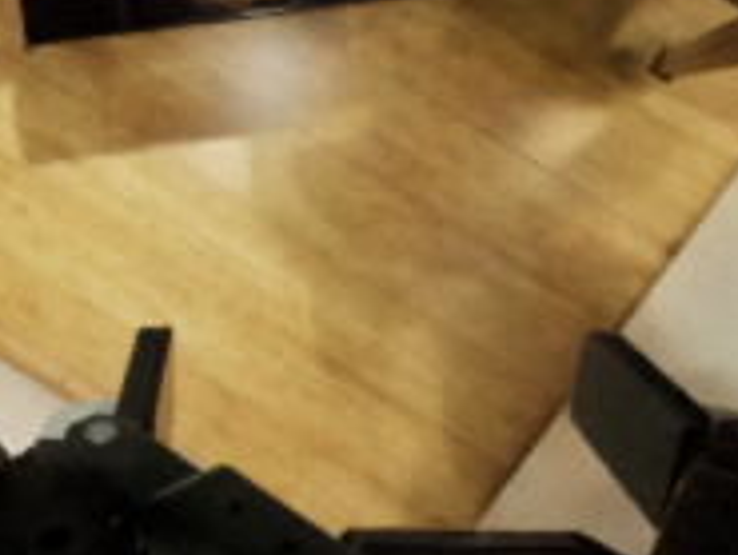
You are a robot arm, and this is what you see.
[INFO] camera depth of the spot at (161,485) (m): 0.097
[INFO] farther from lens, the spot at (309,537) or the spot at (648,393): spot at (648,393)
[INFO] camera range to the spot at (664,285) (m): 1.170
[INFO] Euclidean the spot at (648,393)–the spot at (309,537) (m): 0.080
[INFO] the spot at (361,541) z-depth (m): 0.097
